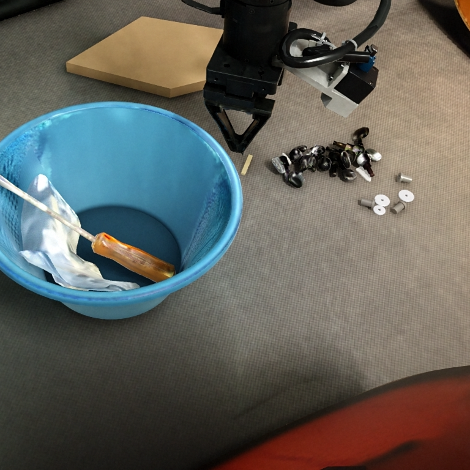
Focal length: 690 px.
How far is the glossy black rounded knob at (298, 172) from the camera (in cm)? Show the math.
Real span: about 4.7 cm
Edges: (292, 185), (309, 151)
Span in the image = sqrt((309 - 292)^2 + (185 - 151)^2) = 38 px
Distance = focal length * real span / span in the image = 690 * 4.7 / 38 = 85.3 cm
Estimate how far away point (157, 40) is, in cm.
92.8
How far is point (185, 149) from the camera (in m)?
0.69
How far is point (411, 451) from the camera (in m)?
0.38
